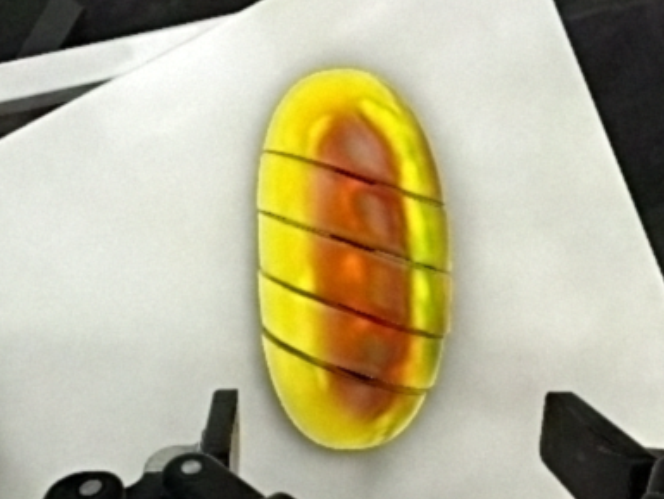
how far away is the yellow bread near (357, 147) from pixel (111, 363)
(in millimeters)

Estimated: 141 millimeters.

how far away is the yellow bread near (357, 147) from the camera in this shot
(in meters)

Close to 0.198 meters.

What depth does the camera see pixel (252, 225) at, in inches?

The depth is 8.9 inches.

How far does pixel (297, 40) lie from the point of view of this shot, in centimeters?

22.2 centimeters from the camera.

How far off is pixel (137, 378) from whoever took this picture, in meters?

That's 0.227 meters.

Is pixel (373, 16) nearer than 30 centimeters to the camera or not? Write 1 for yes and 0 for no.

1

